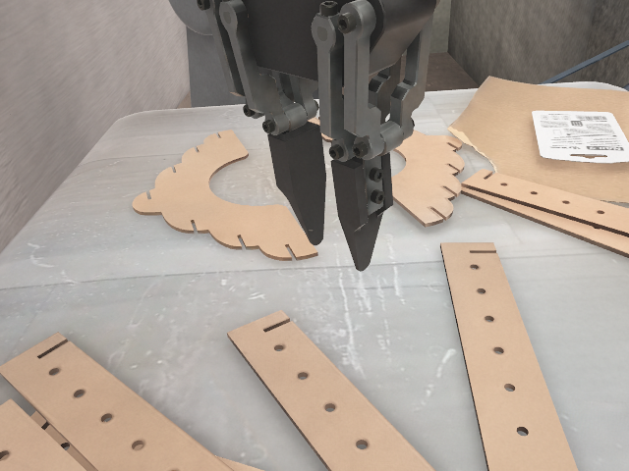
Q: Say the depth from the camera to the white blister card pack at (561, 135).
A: 0.471 metres
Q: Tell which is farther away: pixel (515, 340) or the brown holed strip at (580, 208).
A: the brown holed strip at (580, 208)
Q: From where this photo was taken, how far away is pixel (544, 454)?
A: 0.216 metres
